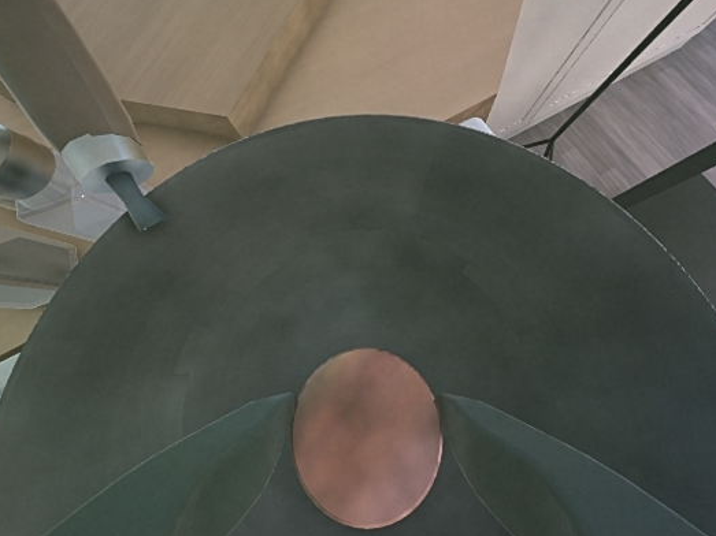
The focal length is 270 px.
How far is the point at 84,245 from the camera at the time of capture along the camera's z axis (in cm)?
22.5

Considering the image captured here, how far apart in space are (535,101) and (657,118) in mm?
727

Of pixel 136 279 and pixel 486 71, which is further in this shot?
pixel 486 71

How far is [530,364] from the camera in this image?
0.151m

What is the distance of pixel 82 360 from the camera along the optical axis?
12.2cm

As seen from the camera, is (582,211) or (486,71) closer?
(582,211)

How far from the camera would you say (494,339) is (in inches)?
6.40

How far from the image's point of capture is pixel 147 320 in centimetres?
13.9

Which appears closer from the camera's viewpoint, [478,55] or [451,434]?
[451,434]

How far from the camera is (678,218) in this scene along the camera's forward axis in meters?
0.823

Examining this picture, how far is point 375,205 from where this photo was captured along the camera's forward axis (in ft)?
0.508

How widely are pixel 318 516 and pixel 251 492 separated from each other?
0.361ft

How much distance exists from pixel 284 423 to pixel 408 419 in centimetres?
4.9

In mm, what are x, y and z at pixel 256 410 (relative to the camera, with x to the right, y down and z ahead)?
(-34, 47, 94)

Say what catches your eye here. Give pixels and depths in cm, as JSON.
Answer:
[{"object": "reddish-brown disc", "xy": [362, 479], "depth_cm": 10.4}]

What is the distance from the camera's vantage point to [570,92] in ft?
3.408

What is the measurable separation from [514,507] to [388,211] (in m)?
0.128

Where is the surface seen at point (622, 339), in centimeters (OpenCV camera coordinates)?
(11.4, 3.0, 11.8)
